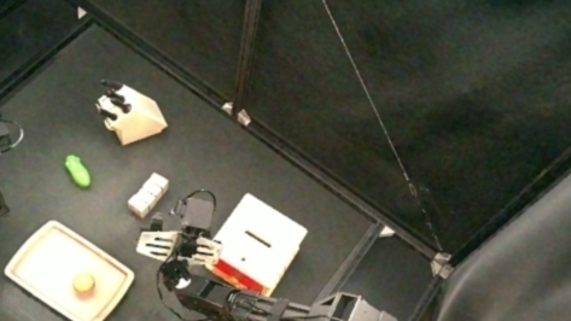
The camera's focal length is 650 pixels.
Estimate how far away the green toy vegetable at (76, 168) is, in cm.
141.1
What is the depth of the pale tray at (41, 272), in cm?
131.8
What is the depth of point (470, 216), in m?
1.290
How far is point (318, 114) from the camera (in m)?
1.344
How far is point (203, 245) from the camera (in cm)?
117.4
